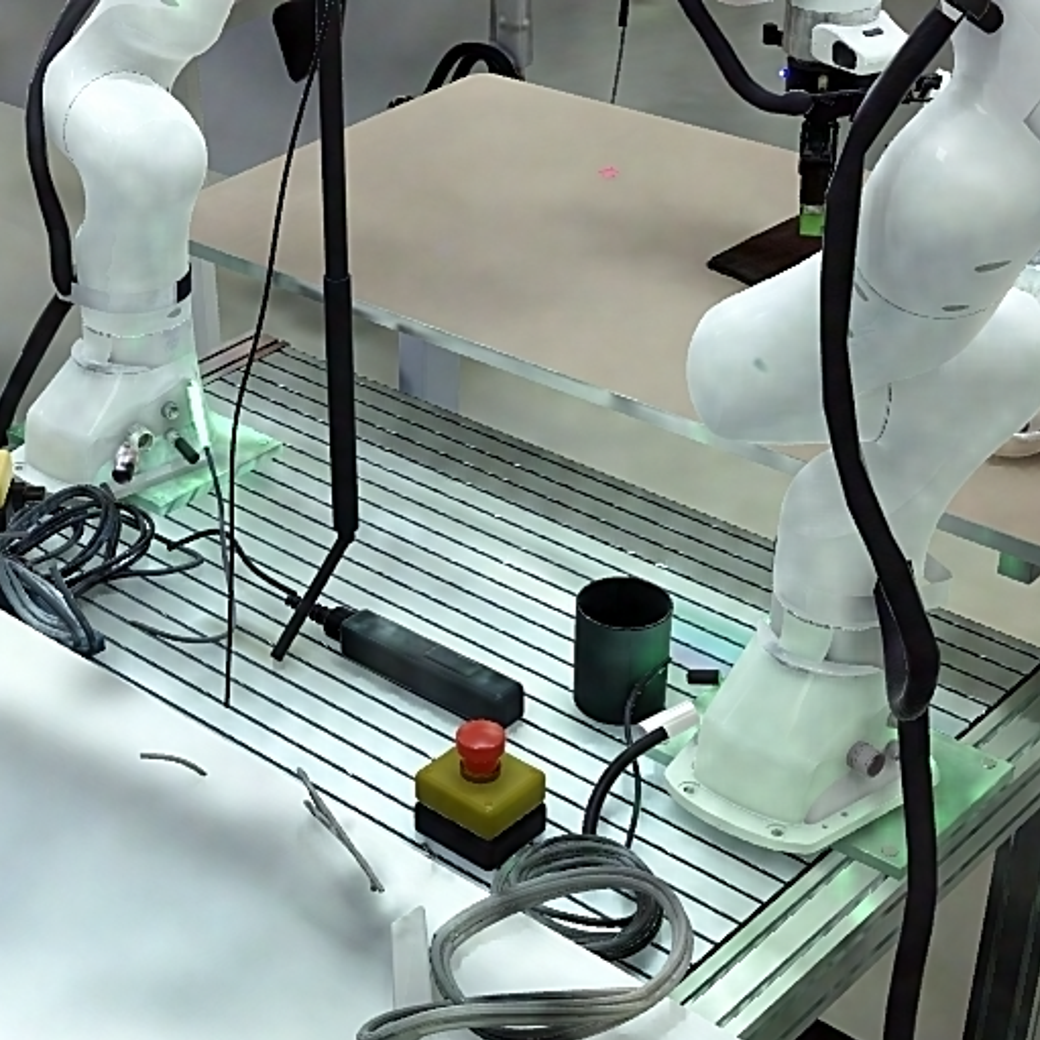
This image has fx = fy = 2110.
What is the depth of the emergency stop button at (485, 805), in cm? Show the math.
Physical size ≈ 9.4 cm
Endpoints: (437, 757), (524, 844)
Size in pixels = √((524 − 437)² + (844 − 757)²) = 123 px
Depth = focal length × physical size / size in pixels = 2110 × 9.4 / 123 = 161.3 cm
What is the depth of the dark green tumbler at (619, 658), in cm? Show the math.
Physical size ≈ 12.4 cm
Endpoints: (614, 724), (627, 576)
Size in pixels = √((627 − 614)² + (724 − 576)²) = 149 px
Depth = focal length × physical size / size in pixels = 2110 × 12.4 / 149 = 175.6 cm
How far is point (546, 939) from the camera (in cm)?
138.8
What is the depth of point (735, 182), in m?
2.342
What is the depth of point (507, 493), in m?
2.086
